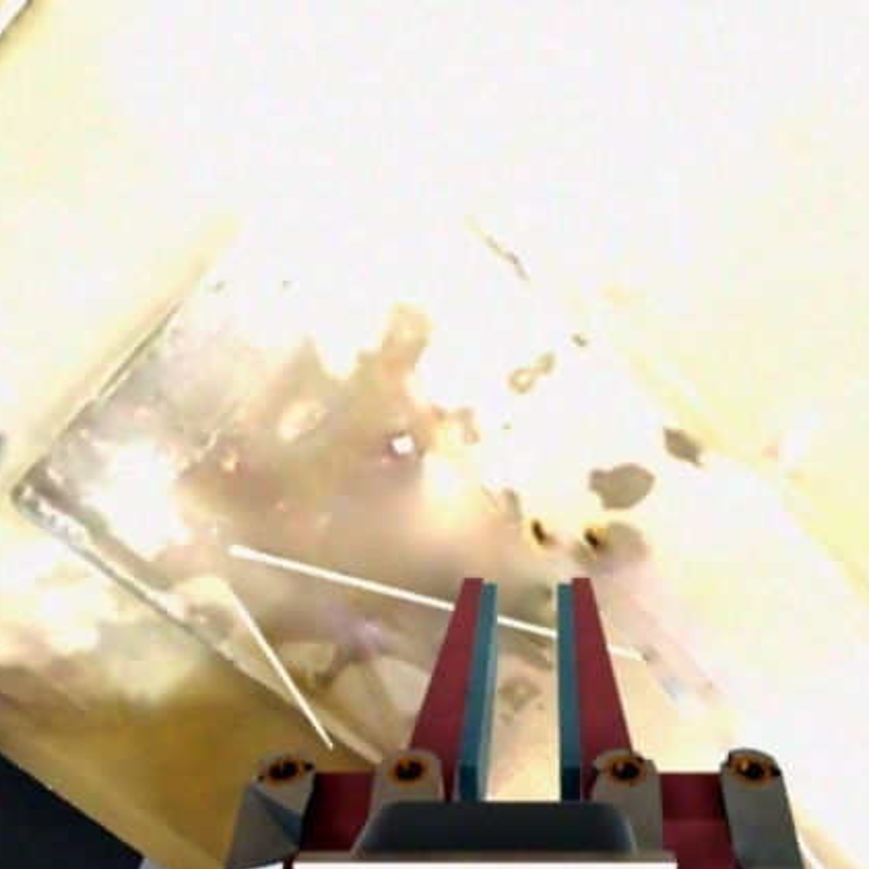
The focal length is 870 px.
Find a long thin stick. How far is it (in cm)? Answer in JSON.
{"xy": [244, 554], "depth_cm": 22.2}
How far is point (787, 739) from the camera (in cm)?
25.9
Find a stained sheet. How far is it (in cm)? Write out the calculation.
Location: (477, 444)
Edge pixels: (305, 716), (650, 367)
Size in the image = √((650 − 305)² + (716 − 367)²) = 491 px
Physical size ≈ 13.5 cm
Distance from the camera = focal length × physical size ÷ size in the image = 870 × 13.5 ÷ 491 = 23.9 cm
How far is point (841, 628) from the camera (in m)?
0.245
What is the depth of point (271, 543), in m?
0.225
